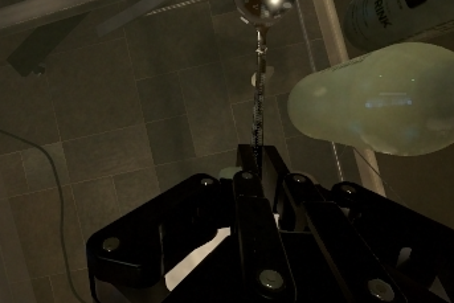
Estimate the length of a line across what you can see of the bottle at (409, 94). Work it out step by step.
Actual size ≈ 4.5 cm
Edge pixels: (409, 42), (409, 155)
Size in the image = 155 - 42 = 113 px
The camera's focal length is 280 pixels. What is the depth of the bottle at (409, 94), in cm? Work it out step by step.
Depth = focal length · actual size / size in the image = 280 · 4.5 / 113 = 11.2 cm
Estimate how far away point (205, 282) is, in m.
0.07
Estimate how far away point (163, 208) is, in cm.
10.0
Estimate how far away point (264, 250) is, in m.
0.08
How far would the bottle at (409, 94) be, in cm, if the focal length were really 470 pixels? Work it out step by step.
Depth = focal length · actual size / size in the image = 470 · 4.5 / 113 = 18.7 cm
